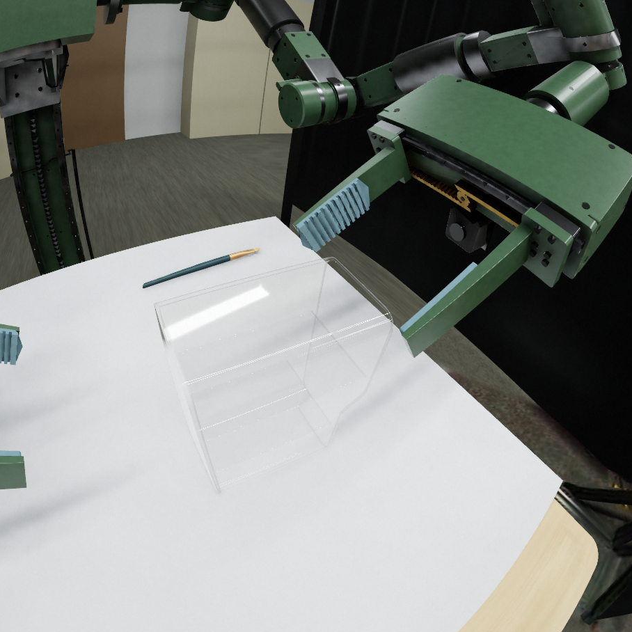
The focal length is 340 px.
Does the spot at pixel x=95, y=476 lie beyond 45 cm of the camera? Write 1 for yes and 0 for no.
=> 0
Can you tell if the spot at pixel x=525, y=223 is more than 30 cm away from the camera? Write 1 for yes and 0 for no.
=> 0
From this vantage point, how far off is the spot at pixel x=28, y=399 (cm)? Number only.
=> 20.6
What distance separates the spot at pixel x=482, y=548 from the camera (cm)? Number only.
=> 18.2
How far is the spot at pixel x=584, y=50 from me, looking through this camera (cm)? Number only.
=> 14.1
